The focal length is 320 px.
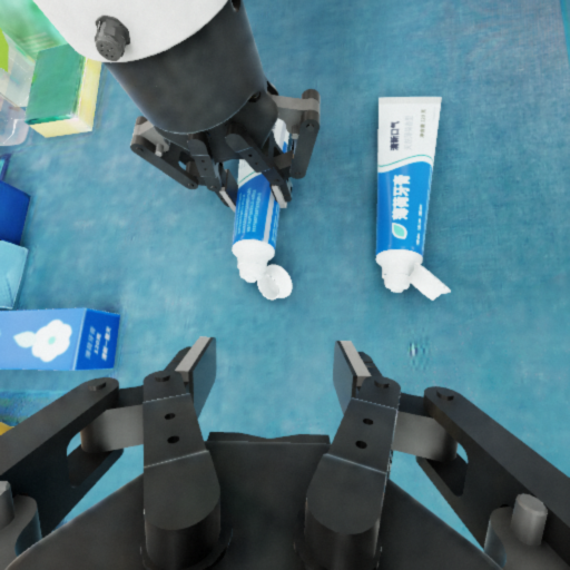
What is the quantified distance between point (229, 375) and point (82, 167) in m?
0.314

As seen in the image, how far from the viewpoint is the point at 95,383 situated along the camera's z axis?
0.098 meters

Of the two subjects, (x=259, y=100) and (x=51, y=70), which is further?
(x=51, y=70)

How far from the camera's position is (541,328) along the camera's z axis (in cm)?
25.4

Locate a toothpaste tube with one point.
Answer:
[415, 146]

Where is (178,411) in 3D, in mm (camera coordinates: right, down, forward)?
(-26, 31, 80)

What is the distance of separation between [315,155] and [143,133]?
17.0cm

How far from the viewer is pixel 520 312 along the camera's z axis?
0.851ft

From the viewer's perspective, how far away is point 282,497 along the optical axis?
63mm

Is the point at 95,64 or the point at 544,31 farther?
the point at 95,64

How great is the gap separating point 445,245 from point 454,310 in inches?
2.26

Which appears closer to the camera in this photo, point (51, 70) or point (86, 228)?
point (86, 228)

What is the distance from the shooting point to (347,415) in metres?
0.080

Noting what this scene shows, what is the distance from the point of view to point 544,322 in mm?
254

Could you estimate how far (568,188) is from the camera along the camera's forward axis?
0.892 ft

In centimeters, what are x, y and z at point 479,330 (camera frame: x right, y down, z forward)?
(15.9, 3.7, 26.3)

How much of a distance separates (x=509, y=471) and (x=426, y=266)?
0.232m

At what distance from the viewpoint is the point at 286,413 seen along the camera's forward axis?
11.01 inches
